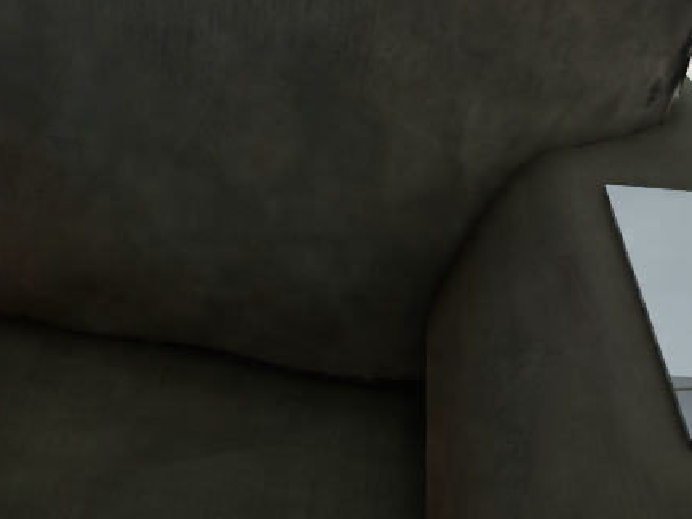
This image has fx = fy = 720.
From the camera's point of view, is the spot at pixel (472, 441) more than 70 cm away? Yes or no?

no

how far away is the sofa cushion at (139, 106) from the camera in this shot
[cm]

59.6 cm

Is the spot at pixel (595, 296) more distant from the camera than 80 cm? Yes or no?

no

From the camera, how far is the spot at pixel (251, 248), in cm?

63.5 cm

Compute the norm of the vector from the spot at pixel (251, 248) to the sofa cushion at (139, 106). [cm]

14.8 cm

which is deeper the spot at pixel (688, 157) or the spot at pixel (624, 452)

the spot at pixel (688, 157)

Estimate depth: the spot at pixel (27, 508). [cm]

59.5 cm

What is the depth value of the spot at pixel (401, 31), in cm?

55.7 cm

